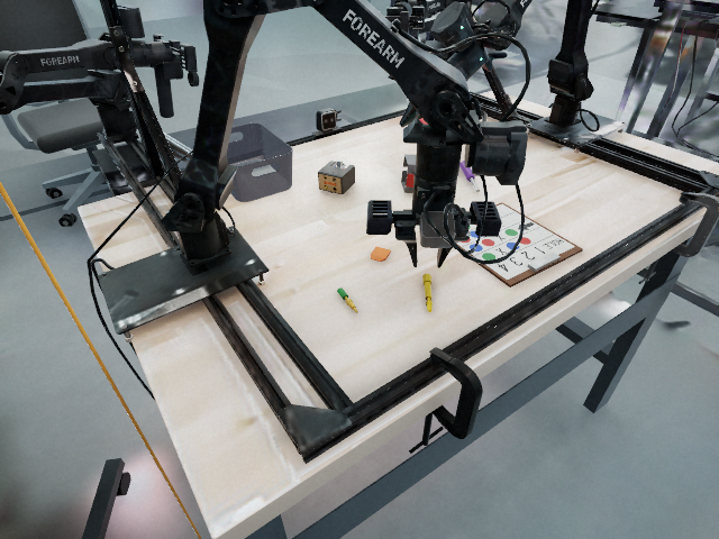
Measured point to point, the spot at (712, 343) and the block located at (346, 182) are 1624 millimetres apart.
Comparing how far the spot at (371, 522) and the spot at (473, 190) are from the camera, the farther is the spot at (371, 522).
The distance from the camera to the block located at (346, 182) comes out to 912 millimetres.
